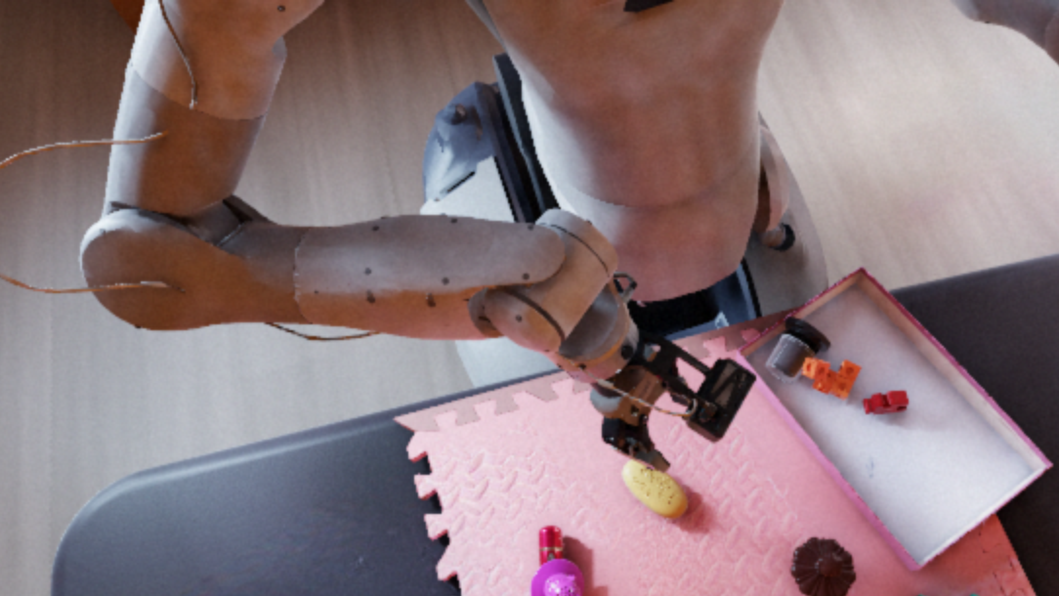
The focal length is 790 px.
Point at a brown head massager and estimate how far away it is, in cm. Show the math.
Pixel: (815, 575)
Edge pixels: (789, 570), (853, 570)
Size in pixels = 853 - 789 = 64 px
Physical size ~ 6.4 cm
Depth = focal length * physical size / size in pixels = 790 * 6.4 / 64 = 79.0 cm
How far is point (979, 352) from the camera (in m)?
0.945
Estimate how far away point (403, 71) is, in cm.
183.8
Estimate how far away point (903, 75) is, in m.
1.799
